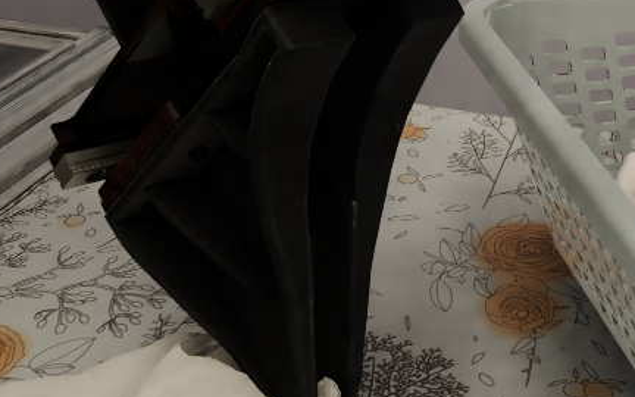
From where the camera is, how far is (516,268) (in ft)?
1.51

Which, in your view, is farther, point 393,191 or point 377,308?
point 393,191

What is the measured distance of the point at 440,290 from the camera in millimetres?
448

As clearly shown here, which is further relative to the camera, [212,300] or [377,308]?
[377,308]

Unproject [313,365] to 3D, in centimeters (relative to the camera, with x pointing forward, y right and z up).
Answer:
(31.5, -0.1, -4.5)

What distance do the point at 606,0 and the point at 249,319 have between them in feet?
0.67

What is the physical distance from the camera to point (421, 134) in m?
0.56

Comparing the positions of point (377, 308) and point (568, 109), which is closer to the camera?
point (377, 308)

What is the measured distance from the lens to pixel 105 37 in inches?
28.30

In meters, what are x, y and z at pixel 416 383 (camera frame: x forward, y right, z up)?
(0.399, 0.034, -0.063)

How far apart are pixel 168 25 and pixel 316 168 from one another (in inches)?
2.30

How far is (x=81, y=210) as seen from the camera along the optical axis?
20.16 inches

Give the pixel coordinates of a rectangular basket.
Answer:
(497, 28)

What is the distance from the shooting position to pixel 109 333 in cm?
43.2

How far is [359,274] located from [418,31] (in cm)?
7.0

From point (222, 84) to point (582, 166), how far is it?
10.3 cm

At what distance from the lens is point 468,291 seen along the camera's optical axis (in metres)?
0.45

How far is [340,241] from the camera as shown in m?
0.32
